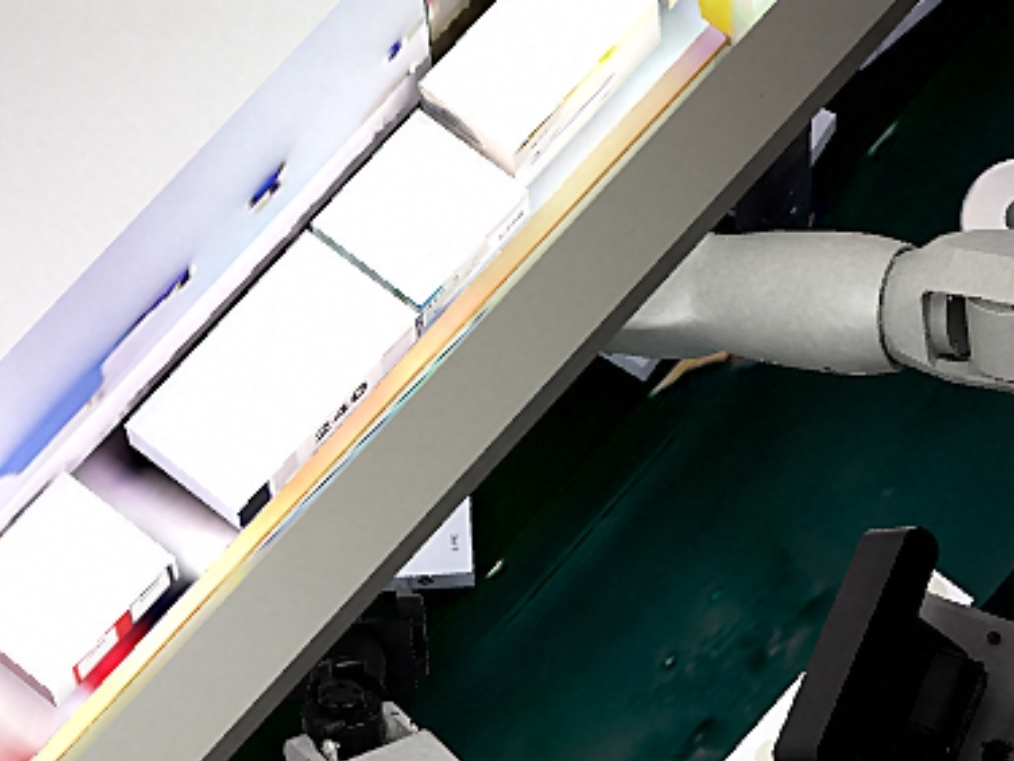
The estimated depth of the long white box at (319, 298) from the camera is 13 ft.
